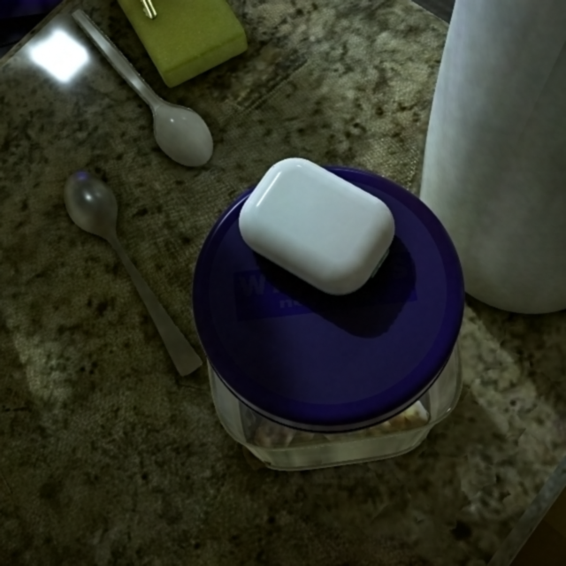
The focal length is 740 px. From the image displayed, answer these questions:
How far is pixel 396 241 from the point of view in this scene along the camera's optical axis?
31.1cm

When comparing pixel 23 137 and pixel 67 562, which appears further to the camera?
pixel 23 137

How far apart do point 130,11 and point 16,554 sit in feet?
1.255

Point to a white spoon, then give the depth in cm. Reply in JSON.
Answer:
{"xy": [172, 135], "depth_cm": 52.0}

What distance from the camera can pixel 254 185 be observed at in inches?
20.36

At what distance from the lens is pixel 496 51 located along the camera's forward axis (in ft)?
0.938

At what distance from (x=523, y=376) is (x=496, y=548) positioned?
10.5cm

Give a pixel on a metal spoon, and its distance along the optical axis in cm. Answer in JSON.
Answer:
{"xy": [85, 211], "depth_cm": 50.7}

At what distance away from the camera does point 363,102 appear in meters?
0.533

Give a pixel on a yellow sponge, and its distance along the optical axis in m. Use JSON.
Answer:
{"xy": [216, 31], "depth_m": 0.535}

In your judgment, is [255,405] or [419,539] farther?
[419,539]

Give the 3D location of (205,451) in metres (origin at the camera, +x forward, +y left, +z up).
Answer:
(0.460, 0.048, -0.105)

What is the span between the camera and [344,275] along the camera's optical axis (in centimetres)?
28.6

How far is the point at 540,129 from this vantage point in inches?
11.64

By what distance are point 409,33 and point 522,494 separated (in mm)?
334

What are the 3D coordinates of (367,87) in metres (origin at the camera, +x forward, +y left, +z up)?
(0.537, -0.061, 0.142)

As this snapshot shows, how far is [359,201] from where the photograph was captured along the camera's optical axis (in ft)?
0.965

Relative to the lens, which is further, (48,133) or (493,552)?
(48,133)

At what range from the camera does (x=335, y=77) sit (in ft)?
1.776

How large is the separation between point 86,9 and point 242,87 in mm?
146
